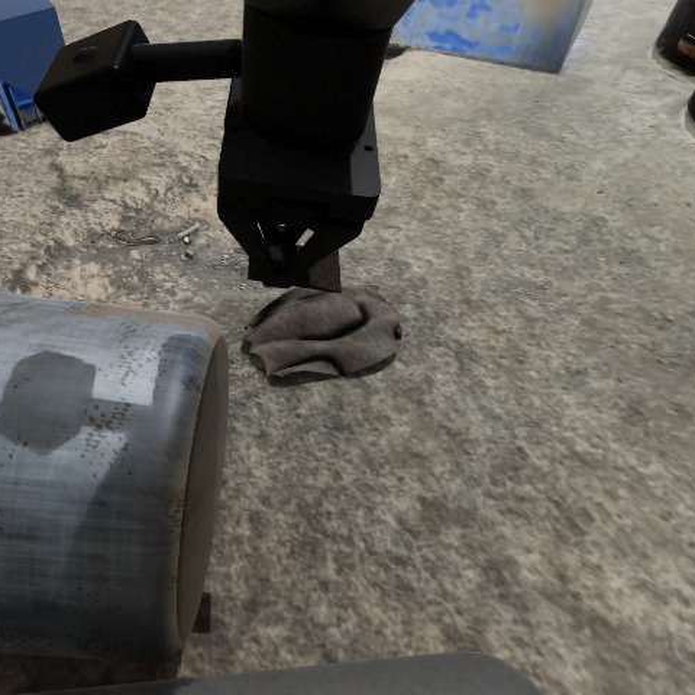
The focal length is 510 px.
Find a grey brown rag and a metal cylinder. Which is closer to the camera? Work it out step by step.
Grey brown rag: at (342, 338), depth ≈ 62.6 cm
Metal cylinder: at (116, 429), depth ≈ 27.2 cm
Compare the depths: 27.2 < 62.6
Answer: metal cylinder
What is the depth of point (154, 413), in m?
0.278
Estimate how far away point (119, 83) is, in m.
0.196
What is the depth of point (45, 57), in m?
0.957
